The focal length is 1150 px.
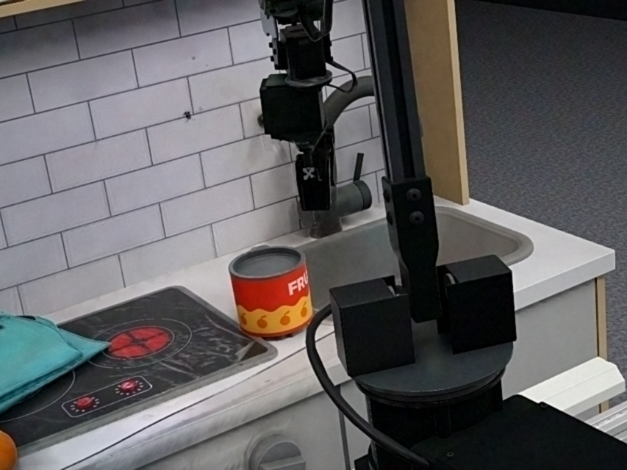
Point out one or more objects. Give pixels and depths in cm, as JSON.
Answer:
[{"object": "turquoise folded cloth", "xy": [10, 343], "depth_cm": 95.0}, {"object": "tap lever", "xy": [359, 161], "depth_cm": 118.5}]

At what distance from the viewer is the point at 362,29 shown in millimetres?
1169

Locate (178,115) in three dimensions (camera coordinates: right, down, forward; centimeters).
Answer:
(-12.7, -11.3, 108.6)

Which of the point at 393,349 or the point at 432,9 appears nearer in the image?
the point at 393,349

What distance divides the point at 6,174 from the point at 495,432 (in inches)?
21.08

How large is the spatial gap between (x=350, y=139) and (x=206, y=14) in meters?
0.21

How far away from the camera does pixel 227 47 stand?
3.591 feet

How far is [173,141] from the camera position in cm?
109.0

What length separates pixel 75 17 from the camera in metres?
1.01

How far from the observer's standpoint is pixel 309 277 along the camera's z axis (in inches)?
44.79

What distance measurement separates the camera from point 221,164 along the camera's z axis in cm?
112.3

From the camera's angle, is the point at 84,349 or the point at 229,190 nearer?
the point at 84,349

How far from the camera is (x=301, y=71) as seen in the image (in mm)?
933

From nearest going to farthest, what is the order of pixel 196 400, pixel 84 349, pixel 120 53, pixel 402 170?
pixel 402 170 < pixel 196 400 < pixel 84 349 < pixel 120 53

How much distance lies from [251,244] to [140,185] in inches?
5.55

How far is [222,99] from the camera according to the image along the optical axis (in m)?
1.11

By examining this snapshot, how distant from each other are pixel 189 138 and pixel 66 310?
198 mm

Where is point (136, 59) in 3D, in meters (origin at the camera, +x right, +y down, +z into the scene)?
(-0.162, -0.161, 1.049)
